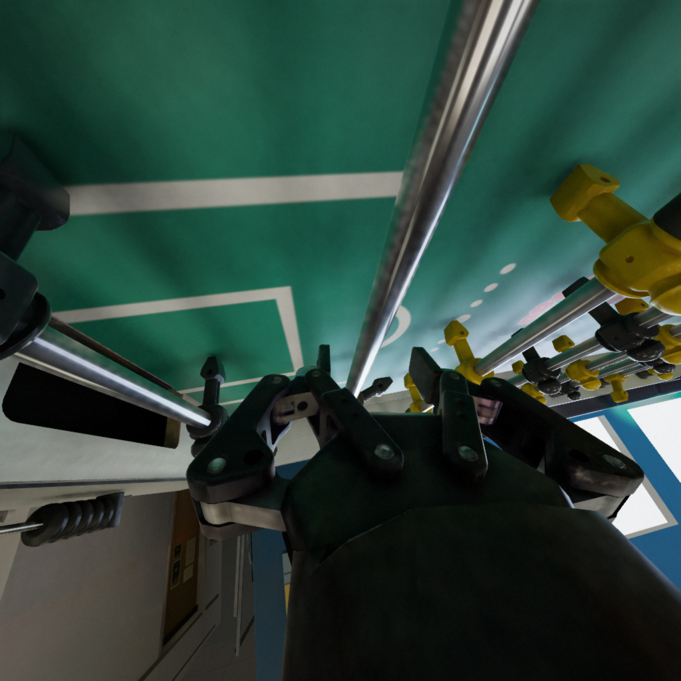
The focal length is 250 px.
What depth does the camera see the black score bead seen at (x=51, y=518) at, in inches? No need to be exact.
Approximately 8 in.
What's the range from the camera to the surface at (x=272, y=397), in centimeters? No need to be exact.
It's roughly 10 cm from the lens.
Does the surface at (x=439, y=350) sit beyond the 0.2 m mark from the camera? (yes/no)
yes
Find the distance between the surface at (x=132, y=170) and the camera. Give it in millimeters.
117 mm.
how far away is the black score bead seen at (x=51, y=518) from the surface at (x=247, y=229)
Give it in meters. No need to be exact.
About 0.30 m apart.
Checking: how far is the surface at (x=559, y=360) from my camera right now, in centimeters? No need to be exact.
Close to 33 cm.
